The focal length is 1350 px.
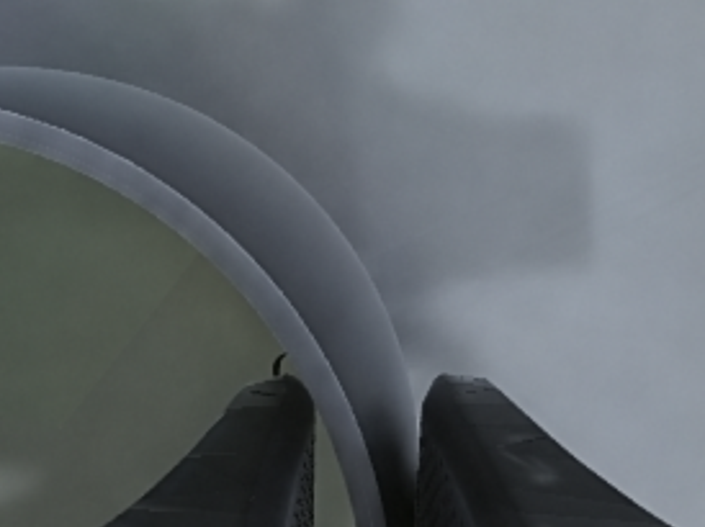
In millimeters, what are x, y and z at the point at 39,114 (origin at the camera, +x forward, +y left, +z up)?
(103, 24, 11)

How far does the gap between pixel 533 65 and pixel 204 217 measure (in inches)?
4.32

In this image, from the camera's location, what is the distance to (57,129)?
0.330 ft

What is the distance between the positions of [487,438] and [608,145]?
0.107 m

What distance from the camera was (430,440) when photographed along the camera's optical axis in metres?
0.109

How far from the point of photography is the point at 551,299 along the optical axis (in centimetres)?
20.2

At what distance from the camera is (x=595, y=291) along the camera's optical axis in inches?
7.95

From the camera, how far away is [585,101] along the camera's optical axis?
201mm

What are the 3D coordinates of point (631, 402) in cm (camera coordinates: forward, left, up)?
(20.2, -4.2, -2.1)

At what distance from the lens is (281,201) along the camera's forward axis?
128 mm

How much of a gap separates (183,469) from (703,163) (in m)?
0.127

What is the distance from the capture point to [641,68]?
20.1 centimetres

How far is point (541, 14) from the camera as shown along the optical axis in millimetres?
201

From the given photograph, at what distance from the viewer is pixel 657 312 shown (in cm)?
20.2

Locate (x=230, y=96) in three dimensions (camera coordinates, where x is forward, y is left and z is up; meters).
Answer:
(0.199, 0.018, 0.025)
